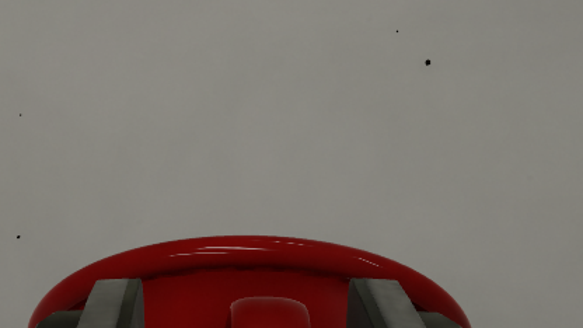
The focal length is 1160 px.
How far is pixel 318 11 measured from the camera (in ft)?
1.265

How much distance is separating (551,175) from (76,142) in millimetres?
141

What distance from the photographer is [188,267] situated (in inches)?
8.10

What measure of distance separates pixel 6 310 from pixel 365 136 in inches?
4.68

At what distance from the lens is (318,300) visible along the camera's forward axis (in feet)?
0.677

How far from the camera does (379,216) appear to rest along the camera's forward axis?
33.5 cm

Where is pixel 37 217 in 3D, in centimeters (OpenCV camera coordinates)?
(-7.2, 1.5, 32.6)

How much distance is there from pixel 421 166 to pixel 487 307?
1.97 inches

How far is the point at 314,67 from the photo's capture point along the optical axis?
0.370 metres

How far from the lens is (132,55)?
368 millimetres

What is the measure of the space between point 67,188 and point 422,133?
0.354 feet

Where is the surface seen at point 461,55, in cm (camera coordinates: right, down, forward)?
(5.4, -3.5, 37.7)

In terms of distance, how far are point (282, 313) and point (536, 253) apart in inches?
6.75

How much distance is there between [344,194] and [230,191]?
3.3 centimetres

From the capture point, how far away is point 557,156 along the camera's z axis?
35.4 cm

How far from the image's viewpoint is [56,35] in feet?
1.218

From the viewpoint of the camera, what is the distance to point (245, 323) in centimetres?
17.2

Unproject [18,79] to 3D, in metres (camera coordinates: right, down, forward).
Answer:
(-0.085, -0.027, 0.358)
